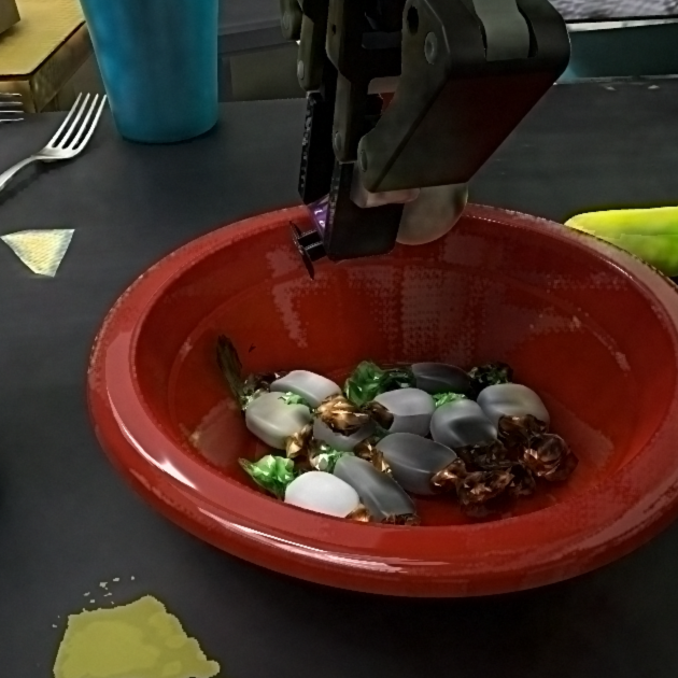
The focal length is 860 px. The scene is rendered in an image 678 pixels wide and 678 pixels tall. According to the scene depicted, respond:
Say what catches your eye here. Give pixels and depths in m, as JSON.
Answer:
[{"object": "blue cup", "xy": [146, 56], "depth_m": 0.472}, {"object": "sweet", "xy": [290, 432], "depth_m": 0.274}]

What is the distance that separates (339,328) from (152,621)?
0.425ft

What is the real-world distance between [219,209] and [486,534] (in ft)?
0.932

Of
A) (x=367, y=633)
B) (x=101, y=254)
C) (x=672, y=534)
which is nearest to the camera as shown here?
(x=367, y=633)

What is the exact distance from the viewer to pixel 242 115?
0.544 meters

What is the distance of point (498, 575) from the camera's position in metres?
0.183

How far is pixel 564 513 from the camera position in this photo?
0.194m

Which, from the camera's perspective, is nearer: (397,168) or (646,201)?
(397,168)

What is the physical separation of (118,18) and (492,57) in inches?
13.68

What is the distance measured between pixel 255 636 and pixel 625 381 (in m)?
0.130

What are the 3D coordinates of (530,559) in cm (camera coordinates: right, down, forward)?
(4.0, 4.7, 18.5)

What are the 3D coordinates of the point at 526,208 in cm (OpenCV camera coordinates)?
(9.1, -6.3, 42.5)

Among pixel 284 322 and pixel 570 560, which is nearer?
pixel 570 560

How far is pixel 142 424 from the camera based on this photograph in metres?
0.218

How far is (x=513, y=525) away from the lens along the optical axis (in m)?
0.192

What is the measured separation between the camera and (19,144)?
1.696 feet

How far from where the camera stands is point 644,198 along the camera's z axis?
430 millimetres

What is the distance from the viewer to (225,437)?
271mm
